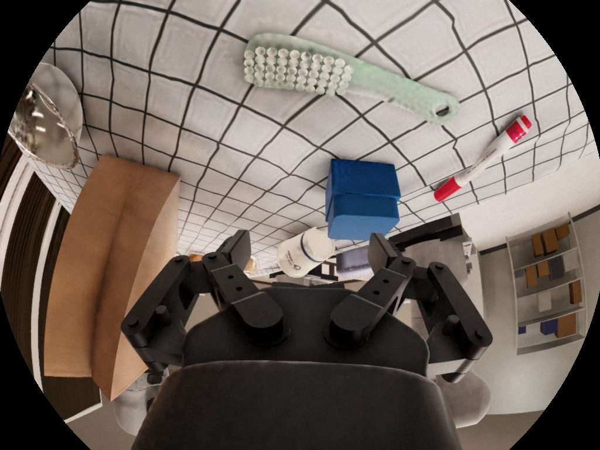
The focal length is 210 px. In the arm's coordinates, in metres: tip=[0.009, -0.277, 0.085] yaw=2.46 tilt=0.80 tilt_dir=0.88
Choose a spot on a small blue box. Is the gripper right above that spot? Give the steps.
Small blue box: pixel (356, 212)
Going straight down, the gripper lands at: (312, 153)
Offset right in the image ~ 0.037 m
Offset up in the image ~ -0.006 m
Image right, in the arm's axes = (cos(yaw), sin(yaw)) = (cos(2.46), sin(2.46)) = (-0.777, 0.630)
Image up, in the arm's axes = (-sin(yaw), cos(yaw)) = (-0.630, -0.777)
Move = offset right * image right + offset up * image up = 0.037 * (-0.777, 0.630) + (-0.006) * (-0.630, -0.777) = (-0.025, 0.028) m
Target = tip + move = (0.009, -0.277) + (-0.025, 0.028) = (-0.016, -0.249) m
Distance to move = sqrt((-0.025)**2 + 0.028**2) = 0.038 m
Lined up (within 0.02 m)? 0.038 >= 0.02, so no
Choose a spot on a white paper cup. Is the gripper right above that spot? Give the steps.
White paper cup: pixel (298, 263)
Going straight down, the gripper lands at: (312, 153)
Offset right in the image ~ -0.017 m
Offset up in the image ~ -0.188 m
Image right, in the arm's axes = (cos(yaw), sin(yaw)) = (cos(2.46), sin(2.46)) = (-0.777, 0.630)
Image up, in the arm's axes = (-sin(yaw), cos(yaw)) = (-0.630, -0.777)
Move = offset right * image right + offset up * image up = -0.017 * (-0.777, 0.630) + (-0.188) * (-0.630, -0.777) = (0.132, 0.135) m
Target = tip + move = (0.009, -0.277) + (0.132, 0.135) = (0.141, -0.142) m
Distance to move = sqrt(0.132**2 + 0.135**2) = 0.189 m
Lined up (within 0.02 m)? 0.189 >= 0.02, so no
